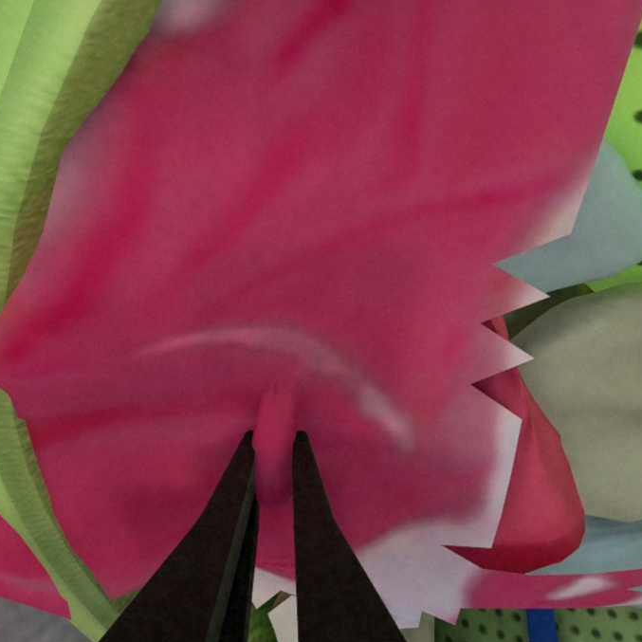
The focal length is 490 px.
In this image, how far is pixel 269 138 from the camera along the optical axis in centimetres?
7.9

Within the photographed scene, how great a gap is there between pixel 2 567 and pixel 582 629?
308mm

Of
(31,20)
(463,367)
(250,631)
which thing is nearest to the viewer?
(31,20)

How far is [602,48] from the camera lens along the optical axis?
0.264 ft

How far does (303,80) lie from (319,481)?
0.077 metres

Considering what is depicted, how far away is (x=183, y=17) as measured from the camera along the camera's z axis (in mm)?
65

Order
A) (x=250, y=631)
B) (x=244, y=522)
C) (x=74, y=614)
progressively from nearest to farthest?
(x=244, y=522) < (x=74, y=614) < (x=250, y=631)

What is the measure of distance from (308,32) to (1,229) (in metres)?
0.054

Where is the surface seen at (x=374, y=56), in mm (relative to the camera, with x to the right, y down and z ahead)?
(8, -42, 77)

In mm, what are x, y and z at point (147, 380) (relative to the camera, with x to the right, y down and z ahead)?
(-36, 12, 99)

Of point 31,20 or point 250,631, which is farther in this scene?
point 250,631

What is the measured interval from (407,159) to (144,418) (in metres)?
0.087

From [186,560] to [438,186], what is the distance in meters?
0.082

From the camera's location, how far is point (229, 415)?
0.123m

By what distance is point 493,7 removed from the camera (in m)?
0.076

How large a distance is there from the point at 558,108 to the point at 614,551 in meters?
0.254

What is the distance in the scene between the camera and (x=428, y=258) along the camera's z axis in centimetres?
10.6

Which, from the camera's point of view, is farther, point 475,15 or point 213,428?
point 213,428

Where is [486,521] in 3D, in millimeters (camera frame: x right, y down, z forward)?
(49, 59, 144)

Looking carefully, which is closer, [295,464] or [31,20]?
[31,20]

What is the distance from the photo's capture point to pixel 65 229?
7.3 centimetres

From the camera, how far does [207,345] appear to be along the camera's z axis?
101 mm

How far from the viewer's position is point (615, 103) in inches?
5.43
